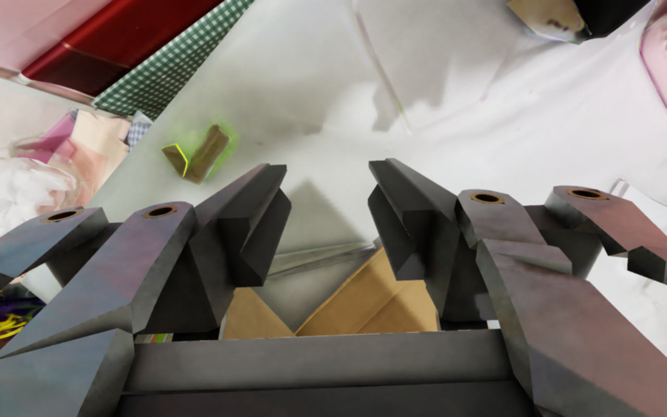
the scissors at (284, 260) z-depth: 17.8 cm
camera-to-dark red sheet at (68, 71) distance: 47.9 cm
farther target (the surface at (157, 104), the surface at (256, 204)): The surface at (157, 104)
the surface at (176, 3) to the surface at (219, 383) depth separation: 46.6 cm
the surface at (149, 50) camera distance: 54.6 cm
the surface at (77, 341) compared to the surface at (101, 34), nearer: The surface at (77, 341)
